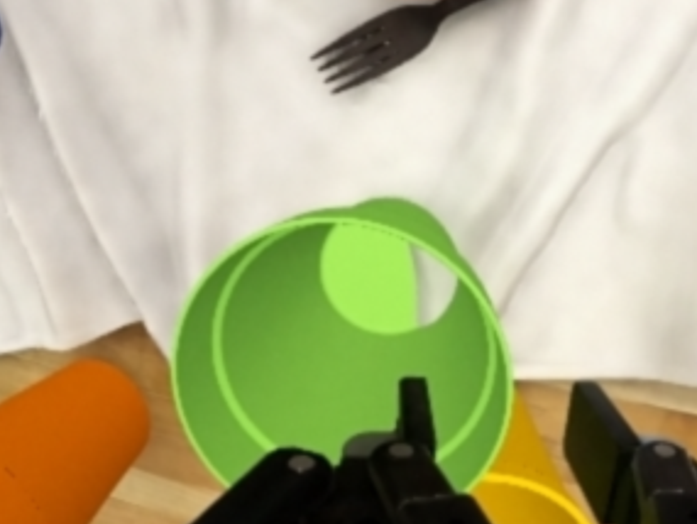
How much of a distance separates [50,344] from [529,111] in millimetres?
268

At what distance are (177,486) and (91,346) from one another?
94 mm

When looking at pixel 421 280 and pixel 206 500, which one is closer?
pixel 421 280

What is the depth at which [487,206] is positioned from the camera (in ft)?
0.897

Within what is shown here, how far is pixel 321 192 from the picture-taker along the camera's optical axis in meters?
0.300

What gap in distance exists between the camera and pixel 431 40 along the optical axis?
27.7cm

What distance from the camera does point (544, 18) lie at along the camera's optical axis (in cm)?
25.5

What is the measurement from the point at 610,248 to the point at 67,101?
0.273m

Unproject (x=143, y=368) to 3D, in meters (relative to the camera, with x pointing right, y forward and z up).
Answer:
(-0.113, 0.338, -0.057)

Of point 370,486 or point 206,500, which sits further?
point 206,500

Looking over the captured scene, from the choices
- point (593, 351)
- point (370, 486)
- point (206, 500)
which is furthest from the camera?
point (206, 500)

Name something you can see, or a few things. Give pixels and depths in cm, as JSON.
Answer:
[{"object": "black utensil", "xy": [409, 20], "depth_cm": 27.7}]

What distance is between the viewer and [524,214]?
278mm

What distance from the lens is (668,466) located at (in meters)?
0.109

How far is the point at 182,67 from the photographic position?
29.2cm

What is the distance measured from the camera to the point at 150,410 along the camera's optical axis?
0.343 meters

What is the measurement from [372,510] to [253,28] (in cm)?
23.9

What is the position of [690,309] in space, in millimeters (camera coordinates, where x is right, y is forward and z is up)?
(157, 268, -20)
